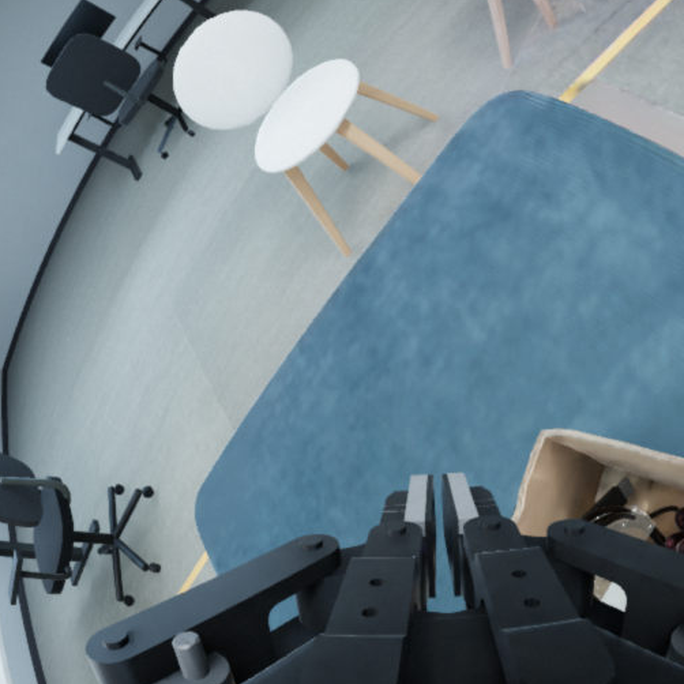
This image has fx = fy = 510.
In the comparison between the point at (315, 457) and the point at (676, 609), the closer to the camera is the point at (676, 609).
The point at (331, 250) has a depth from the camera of 1.84 meters.
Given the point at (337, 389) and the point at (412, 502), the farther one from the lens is the point at (337, 389).
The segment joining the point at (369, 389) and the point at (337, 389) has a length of 0.05 meters.
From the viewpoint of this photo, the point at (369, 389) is 0.53 meters away.
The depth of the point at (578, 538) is 0.09 meters.
